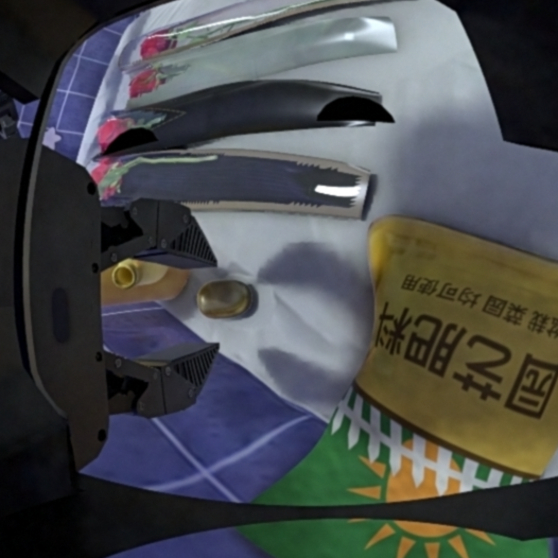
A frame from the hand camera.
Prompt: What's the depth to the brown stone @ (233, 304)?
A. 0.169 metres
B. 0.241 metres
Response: B.

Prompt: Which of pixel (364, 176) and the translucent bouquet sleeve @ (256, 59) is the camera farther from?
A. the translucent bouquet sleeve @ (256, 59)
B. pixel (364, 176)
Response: A.

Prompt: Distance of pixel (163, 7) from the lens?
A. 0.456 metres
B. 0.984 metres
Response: A.

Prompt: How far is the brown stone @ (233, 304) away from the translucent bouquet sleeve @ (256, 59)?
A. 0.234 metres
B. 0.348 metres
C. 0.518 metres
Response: A.

